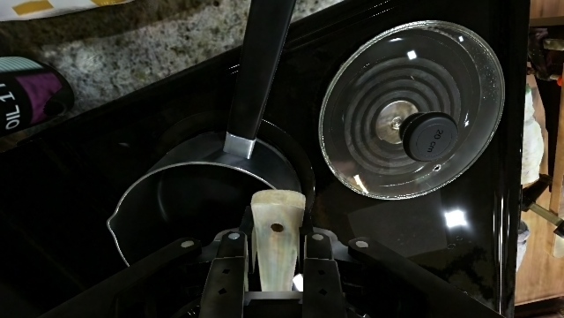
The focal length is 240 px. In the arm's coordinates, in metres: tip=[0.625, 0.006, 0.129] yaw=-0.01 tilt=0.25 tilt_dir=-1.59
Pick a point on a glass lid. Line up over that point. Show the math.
Glass lid: pixel (419, 96)
Going straight down, the gripper lands at: (280, 130)
Error right in the image ≈ 0.141 m
Error up in the image ≈ 0.052 m
Image right, in the arm's axes = (cos(yaw), sin(yaw)) = (cos(-0.01), sin(-0.01)) = (1.000, -0.010)
Image up, in the arm's axes = (-sin(yaw), cos(yaw)) = (0.010, 1.000)
Move = error right × image right + error up × image up = 0.141 × (1.000, -0.010) + 0.052 × (0.010, 1.000) = (0.142, 0.051) m
Goal = tip + move = (0.625, 0.006) + (0.142, 0.051) = (0.767, 0.057) m
Length of the move = √(0.142² + 0.051²) = 0.151 m
Lined up already (within 0.02 m)? 0.151 ≥ 0.02, so no
